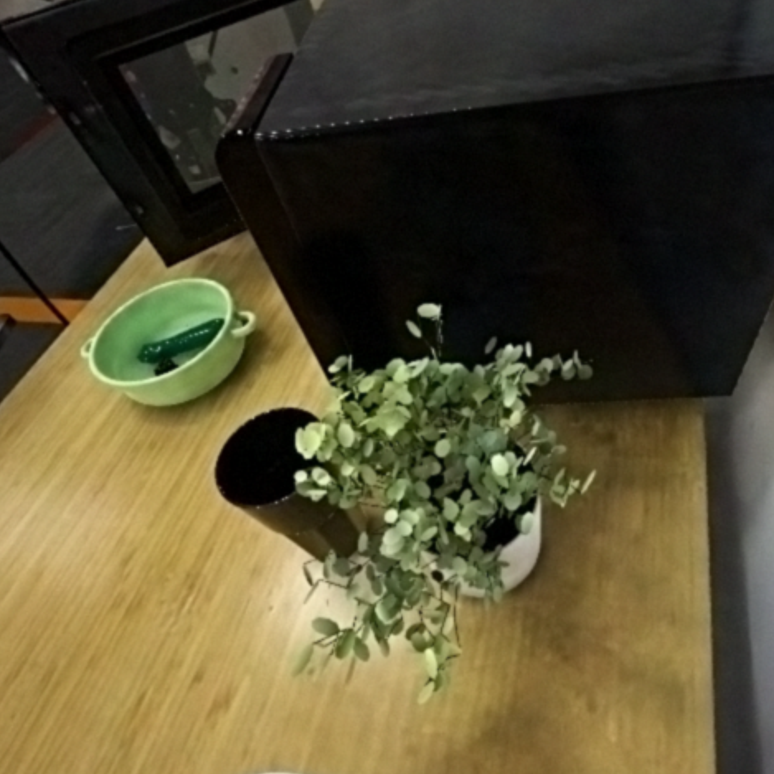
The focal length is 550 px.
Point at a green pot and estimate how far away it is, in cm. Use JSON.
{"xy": [144, 319], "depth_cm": 63.4}
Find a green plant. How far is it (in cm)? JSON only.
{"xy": [434, 486], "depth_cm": 37.6}
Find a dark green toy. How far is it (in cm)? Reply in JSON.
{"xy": [198, 337], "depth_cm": 61.3}
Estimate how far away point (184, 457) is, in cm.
54.2
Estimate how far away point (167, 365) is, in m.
0.592
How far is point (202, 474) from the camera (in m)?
0.526
